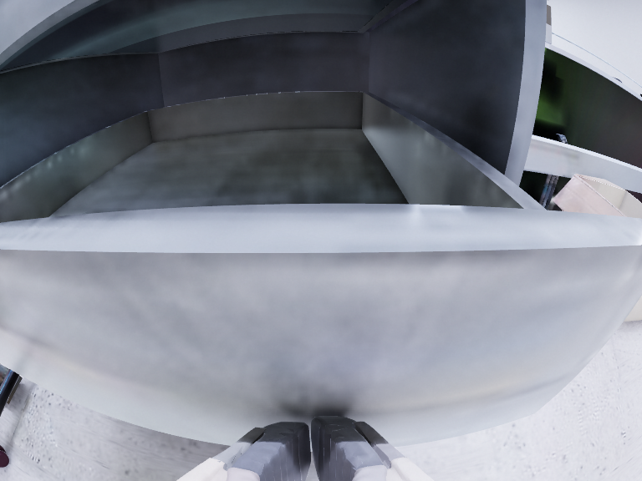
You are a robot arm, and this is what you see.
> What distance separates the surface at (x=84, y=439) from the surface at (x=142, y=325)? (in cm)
67.0 centimetres
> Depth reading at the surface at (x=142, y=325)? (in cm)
6.3 centimetres
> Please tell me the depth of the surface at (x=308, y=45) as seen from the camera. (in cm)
58.4 centimetres
